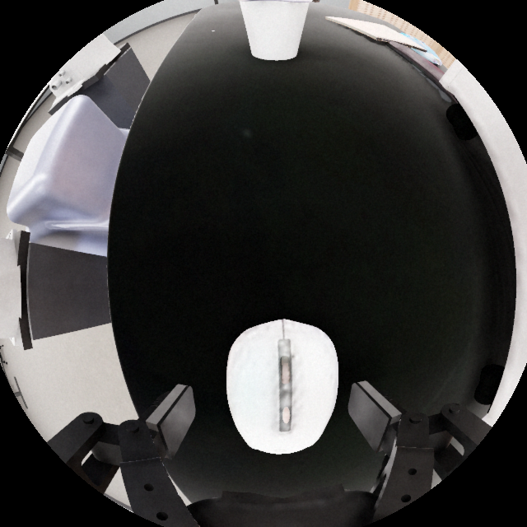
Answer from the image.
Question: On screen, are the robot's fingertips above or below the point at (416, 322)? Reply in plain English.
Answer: In the 2D image, the robot's fingertips are below the point at (416, 322).

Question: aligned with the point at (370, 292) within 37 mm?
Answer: no

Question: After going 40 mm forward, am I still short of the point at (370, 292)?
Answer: no

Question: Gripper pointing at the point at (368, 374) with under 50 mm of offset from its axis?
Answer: no

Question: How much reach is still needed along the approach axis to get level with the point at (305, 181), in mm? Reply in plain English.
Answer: The point at (305, 181) lies ahead of the gripper tips, along the gripper axis, by 19 mm.

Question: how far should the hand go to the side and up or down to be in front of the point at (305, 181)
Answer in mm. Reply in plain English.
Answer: The lateral and vertical move bringing the gripper in line with the point at (305, 181) is 22 mm to the right and 130 mm up.

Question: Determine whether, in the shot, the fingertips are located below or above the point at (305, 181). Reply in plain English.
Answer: In the shot, the fingertips are below the point at (305, 181).

